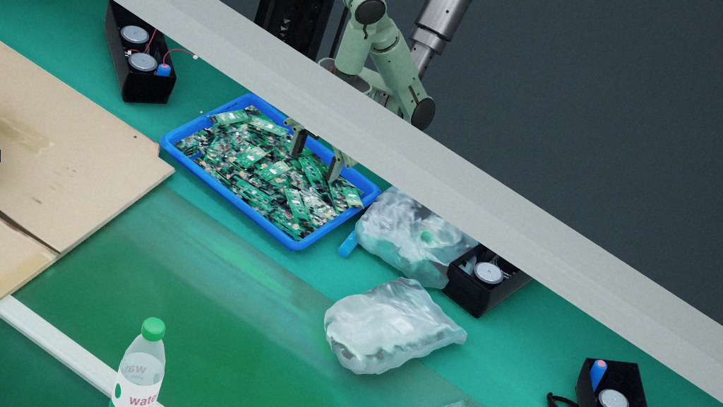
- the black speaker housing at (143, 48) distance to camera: 3.3 meters
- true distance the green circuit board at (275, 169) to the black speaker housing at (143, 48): 0.4 meters
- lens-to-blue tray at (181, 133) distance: 3.1 meters
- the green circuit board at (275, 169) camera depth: 3.1 meters
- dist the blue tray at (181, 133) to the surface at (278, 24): 0.7 meters
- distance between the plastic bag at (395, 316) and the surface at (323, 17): 1.0 meters
